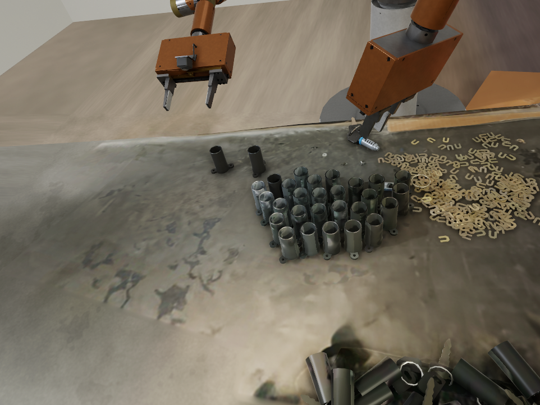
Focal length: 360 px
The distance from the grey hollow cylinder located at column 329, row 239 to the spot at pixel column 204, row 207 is 22 cm.
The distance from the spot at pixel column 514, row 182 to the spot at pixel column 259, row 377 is 43 cm.
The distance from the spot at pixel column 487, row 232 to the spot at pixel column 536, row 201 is 9 cm.
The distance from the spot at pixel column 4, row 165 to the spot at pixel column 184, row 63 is 45 cm.
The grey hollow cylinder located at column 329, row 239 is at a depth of 45 cm.
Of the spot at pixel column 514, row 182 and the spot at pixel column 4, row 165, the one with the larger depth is the spot at pixel column 4, row 165.
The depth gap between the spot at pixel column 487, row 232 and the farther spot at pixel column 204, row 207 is 12 cm.
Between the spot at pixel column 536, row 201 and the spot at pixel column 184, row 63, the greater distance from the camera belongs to the spot at pixel column 184, row 63.
